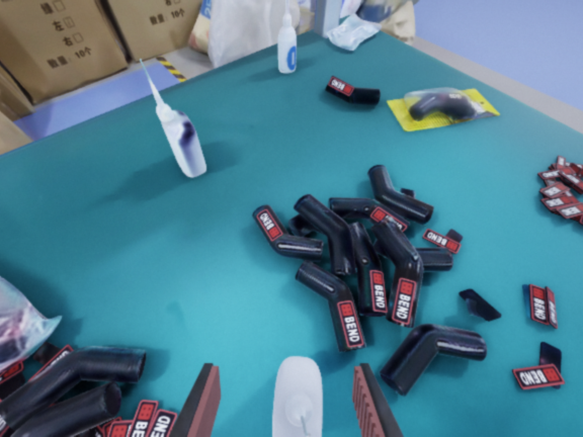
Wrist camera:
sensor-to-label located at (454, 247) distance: 26.6 centimetres.
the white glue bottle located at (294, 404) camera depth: 13.6 centimetres.
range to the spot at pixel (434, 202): 30.2 centimetres.
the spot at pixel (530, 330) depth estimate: 23.3 centimetres.
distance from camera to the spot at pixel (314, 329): 23.0 centimetres.
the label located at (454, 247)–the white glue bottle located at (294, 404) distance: 22.1 centimetres.
